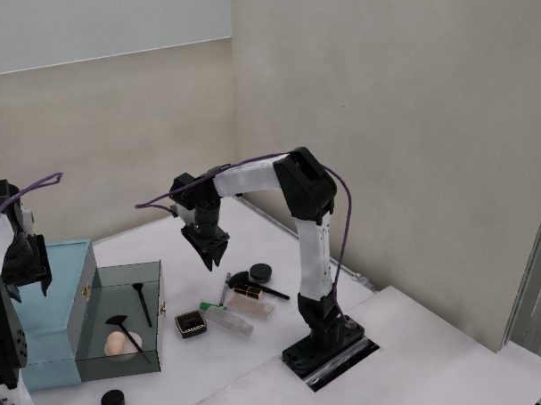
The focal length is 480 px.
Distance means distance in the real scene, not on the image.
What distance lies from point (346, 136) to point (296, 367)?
59.4 centimetres

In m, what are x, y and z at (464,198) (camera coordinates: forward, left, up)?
(1.021, -0.415, 0.009)

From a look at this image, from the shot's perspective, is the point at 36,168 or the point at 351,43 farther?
the point at 36,168

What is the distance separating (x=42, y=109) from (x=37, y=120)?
0.033m

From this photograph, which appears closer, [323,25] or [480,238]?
[480,238]

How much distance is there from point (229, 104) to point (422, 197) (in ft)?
2.597

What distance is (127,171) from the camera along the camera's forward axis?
1.493 meters

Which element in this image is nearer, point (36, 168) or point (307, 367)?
point (307, 367)

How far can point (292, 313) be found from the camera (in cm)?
120.9

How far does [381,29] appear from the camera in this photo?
3.478ft

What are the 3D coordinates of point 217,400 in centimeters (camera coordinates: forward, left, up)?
(98.0, 11.1, -40.9)

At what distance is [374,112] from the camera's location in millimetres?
1150

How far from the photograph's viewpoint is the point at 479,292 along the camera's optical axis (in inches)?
41.97

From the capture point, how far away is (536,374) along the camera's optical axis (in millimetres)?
1031

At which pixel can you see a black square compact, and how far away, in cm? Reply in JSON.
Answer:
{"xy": [198, 322], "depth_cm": 115.0}

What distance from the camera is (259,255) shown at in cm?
142.8

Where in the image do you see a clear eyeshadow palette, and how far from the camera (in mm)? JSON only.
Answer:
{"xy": [251, 304], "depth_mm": 1221}

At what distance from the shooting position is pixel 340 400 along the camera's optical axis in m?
0.976

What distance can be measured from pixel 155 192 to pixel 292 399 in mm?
865

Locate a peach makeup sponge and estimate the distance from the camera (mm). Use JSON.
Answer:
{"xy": [118, 341], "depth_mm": 1068}

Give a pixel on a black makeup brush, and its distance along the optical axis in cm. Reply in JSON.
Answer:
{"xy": [241, 275], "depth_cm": 132.6}
